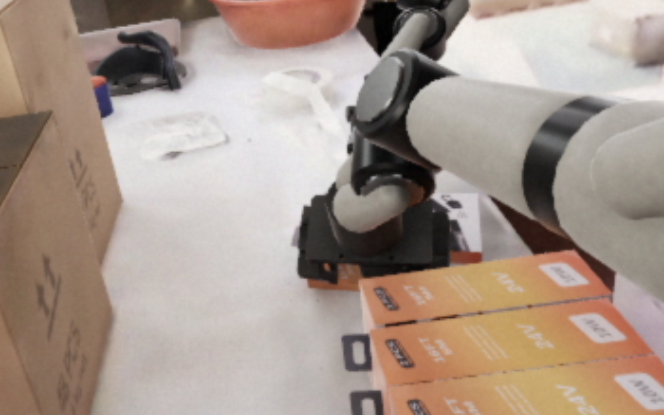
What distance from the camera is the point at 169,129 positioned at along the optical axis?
41.63 inches

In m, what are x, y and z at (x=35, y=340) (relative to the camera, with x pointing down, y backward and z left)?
(0.099, -0.471, 0.218)

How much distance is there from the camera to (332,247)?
590 millimetres

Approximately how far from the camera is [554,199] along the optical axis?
296 millimetres

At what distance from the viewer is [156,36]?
124.5 centimetres

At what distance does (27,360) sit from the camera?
1.484 feet

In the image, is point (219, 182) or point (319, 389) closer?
point (319, 389)

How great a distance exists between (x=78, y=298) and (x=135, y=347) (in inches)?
3.69

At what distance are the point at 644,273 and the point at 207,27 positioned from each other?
4.731 ft

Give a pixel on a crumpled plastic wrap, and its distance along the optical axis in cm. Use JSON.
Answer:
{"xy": [173, 137], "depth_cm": 101.2}

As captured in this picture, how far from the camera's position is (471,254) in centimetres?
66.5

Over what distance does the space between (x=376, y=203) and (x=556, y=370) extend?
5.86 inches

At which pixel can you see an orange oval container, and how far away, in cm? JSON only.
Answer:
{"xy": [317, 6], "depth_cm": 129.3}

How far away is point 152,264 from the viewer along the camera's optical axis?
30.29 inches

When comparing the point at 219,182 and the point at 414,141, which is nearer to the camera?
the point at 414,141

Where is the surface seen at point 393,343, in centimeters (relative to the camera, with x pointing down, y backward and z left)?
(9.3, -49.9, -3.8)

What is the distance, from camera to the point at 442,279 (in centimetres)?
55.5

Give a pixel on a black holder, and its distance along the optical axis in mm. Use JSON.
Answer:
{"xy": [160, 59], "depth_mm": 1278}

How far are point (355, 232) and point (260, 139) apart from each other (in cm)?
50.8

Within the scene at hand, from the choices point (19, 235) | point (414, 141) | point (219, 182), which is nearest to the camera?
point (414, 141)
